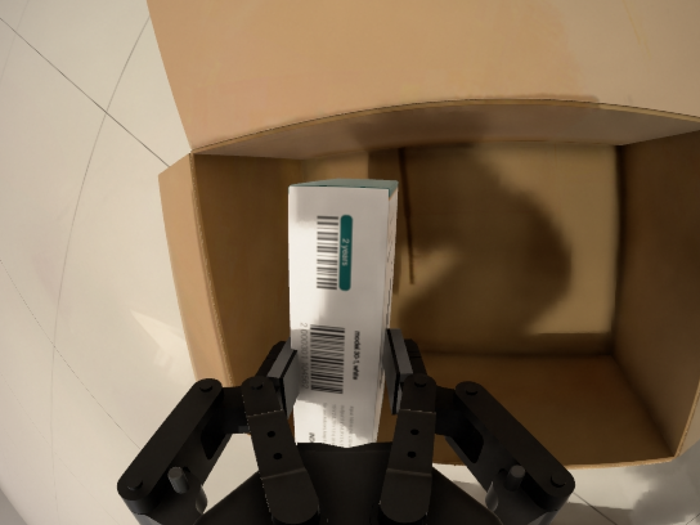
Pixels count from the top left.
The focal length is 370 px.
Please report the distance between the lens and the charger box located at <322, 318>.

14.6 cm

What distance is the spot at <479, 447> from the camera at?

12.2 cm

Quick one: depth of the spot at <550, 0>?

13.9 cm

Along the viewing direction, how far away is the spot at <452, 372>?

35.9 cm

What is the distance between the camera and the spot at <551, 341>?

36.2 cm

